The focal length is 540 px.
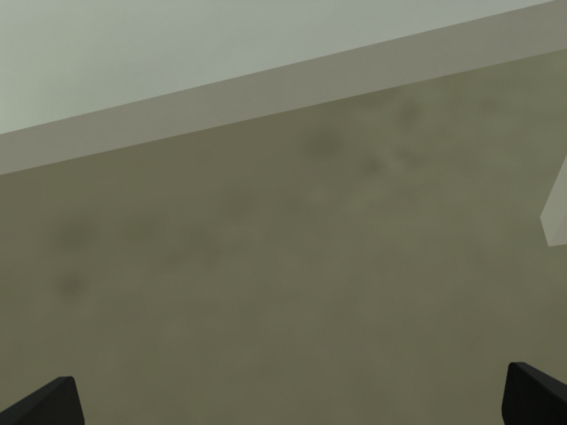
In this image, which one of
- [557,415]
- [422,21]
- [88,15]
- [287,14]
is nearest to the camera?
[557,415]

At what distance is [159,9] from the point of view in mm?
261

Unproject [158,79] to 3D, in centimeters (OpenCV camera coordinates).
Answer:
(-5.7, -6.0, 24.3)

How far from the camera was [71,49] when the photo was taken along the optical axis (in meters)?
0.27

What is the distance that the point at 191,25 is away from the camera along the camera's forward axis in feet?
0.82

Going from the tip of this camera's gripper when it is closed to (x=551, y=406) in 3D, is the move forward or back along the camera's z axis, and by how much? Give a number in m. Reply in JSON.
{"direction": "back", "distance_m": 0.021}

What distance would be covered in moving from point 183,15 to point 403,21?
4.08 inches

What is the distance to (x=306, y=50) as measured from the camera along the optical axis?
22.7 centimetres

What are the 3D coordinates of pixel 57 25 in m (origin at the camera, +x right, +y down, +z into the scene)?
(-0.116, -0.096, 0.276)

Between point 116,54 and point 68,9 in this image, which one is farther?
point 68,9

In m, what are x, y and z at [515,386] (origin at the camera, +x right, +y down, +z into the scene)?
(0.046, 0.035, 0.107)

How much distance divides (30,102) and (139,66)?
0.191 feet

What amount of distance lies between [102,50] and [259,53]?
8.2 cm

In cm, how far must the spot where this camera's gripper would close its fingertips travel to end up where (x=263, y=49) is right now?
16.3

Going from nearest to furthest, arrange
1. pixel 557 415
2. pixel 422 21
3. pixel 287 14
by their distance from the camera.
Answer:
pixel 557 415 < pixel 422 21 < pixel 287 14

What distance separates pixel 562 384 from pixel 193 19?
0.716ft

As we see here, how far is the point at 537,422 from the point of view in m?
0.10

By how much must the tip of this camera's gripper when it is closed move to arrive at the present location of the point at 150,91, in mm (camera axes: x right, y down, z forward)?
(-61, -92, 128)

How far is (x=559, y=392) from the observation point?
92 mm

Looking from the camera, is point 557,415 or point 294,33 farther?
point 294,33

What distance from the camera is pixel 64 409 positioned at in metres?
0.11

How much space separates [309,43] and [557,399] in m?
0.18

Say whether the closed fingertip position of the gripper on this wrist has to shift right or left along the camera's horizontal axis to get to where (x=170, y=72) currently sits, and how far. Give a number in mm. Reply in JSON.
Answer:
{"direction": "left", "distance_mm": 53}

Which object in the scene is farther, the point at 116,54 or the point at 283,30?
the point at 116,54

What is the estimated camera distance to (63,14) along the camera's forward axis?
279mm

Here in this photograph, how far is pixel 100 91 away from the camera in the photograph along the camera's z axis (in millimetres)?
250
